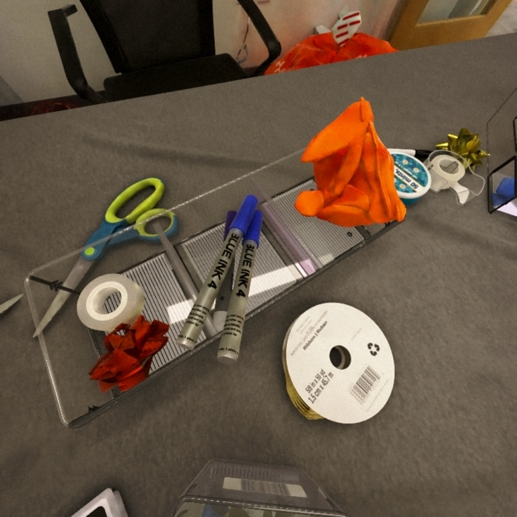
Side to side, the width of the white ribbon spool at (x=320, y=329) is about 4.0in.
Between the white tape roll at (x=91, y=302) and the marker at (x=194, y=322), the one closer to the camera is the marker.
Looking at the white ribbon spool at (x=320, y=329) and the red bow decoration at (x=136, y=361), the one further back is the white ribbon spool.
